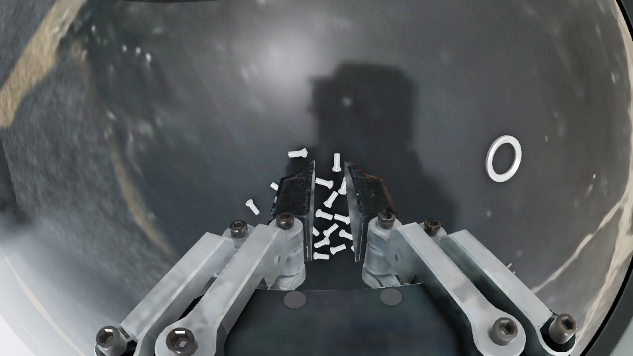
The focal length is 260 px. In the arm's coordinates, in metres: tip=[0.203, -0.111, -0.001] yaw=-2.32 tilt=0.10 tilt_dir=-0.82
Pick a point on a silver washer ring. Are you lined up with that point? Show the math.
Silver washer ring: at (487, 162)
Where the gripper would land: (327, 145)
Offset right in the picture ≈ 0.127 m
Offset up in the picture ≈ -0.012 m
Picture right, in the arm's axes = (cos(yaw), sin(yaw)) = (cos(-2.32), sin(-2.32)) = (-0.681, -0.732)
Picture up, in the arm's axes = (-sin(yaw), cos(yaw)) = (0.732, -0.681)
Move = offset right · picture right + offset up · picture up = 0.127 · (-0.681, -0.732) + (-0.012) · (0.732, -0.681) = (-0.095, -0.085) m
Target = tip + move = (0.203, -0.111) + (-0.095, -0.085) = (0.108, -0.196) m
Distance to move = √((-0.095)² + (-0.085)²) = 0.127 m
Lined up (within 0.02 m)? 0.127 ≥ 0.02, so no
